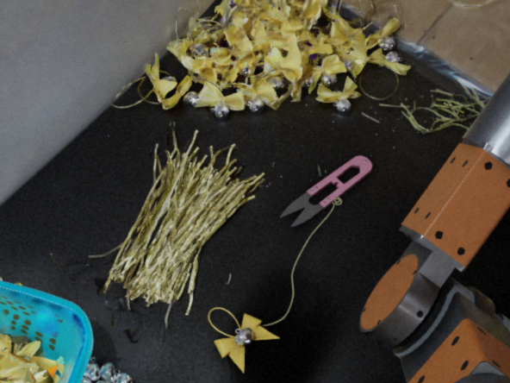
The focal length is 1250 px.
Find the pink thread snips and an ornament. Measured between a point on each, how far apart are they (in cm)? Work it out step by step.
Pink thread snips: pixel (319, 186), depth ≈ 118.7 cm
Ornament: pixel (391, 60), depth ≈ 126.1 cm
Offset in the image plane ≈ 15.0 cm
Depth offset = 126.1 - 118.7 = 7.4 cm
Total distance = sqrt(offset in the image plane^2 + depth offset^2) = sqrt(15.0^2 + 7.4^2) = 16.7 cm
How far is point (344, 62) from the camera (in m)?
1.26
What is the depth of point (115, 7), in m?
1.14
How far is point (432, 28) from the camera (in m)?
1.29
